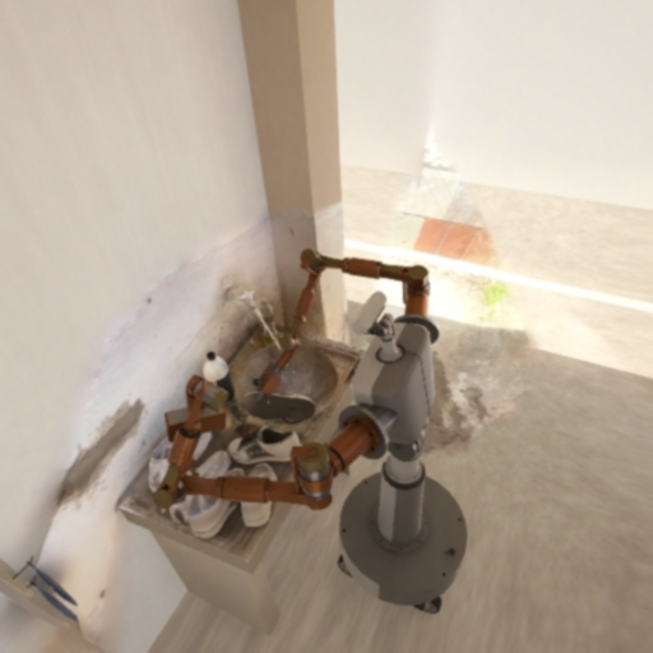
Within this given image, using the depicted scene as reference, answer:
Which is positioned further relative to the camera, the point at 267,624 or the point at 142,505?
the point at 267,624

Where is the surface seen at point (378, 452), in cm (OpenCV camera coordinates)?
(14.3, 34.8, 135.8)

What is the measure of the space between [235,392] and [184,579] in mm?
892

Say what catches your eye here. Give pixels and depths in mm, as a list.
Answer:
- white sneaker (251,452): 1781 mm

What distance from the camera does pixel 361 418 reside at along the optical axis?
4.401ft

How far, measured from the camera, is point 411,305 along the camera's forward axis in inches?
67.06

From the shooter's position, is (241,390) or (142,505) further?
(241,390)

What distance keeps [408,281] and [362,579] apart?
48.29 inches

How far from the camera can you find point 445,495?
7.210 feet

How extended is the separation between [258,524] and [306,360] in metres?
0.81

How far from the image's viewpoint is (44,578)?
1358 millimetres

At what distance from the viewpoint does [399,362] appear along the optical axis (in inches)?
55.81

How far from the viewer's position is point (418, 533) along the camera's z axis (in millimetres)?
2067

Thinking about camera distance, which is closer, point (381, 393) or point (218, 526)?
point (381, 393)

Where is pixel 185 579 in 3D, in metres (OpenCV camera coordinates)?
(-0.619, 1.112, 2.155)

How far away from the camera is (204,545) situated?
1570mm

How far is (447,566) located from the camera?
6.465 ft

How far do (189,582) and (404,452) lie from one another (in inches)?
48.67
